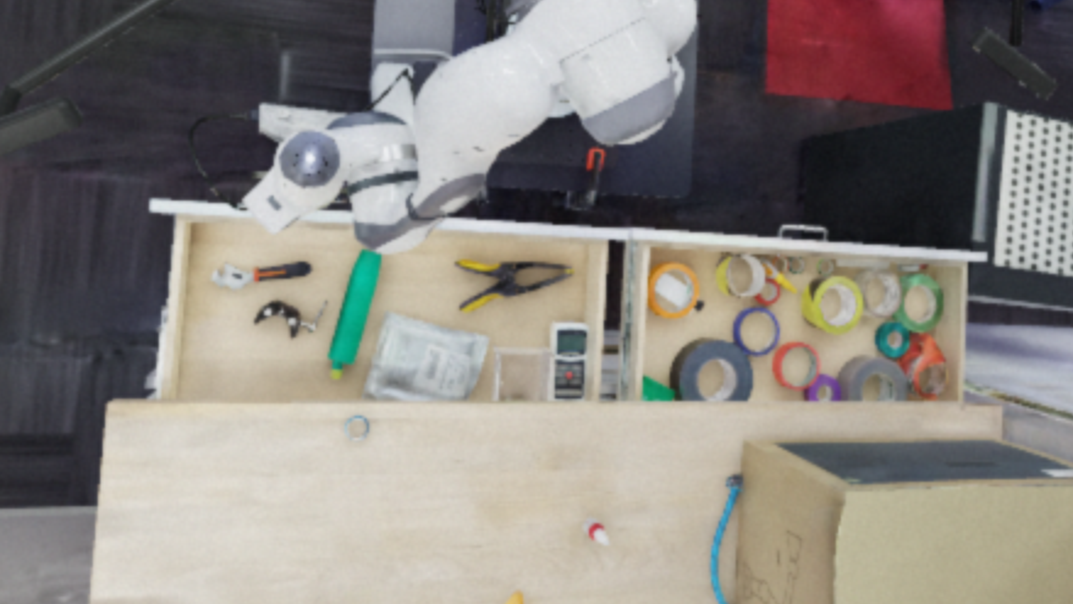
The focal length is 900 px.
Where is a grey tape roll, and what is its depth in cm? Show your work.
Pixel: (868, 365)
Endpoints: (836, 377), (906, 377)
Apparent span = 906 - 836 = 70 px
Real span ~ 14.3 cm
Distance = focal length * real span / apparent span = 900 * 14.3 / 70 = 183.9 cm
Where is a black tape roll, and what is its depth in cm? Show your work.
Pixel: (729, 392)
Endpoints: (670, 369), (752, 369)
Apparent span = 752 - 670 = 82 px
Real span ~ 16.0 cm
Distance = focal length * real span / apparent span = 900 * 16.0 / 82 = 175.6 cm
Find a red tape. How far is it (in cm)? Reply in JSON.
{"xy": [925, 353], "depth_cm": 183.4}
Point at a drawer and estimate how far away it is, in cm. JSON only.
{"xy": [223, 333], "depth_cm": 148.9}
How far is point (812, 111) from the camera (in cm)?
266.9
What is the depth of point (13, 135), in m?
0.974
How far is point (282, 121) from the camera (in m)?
1.237
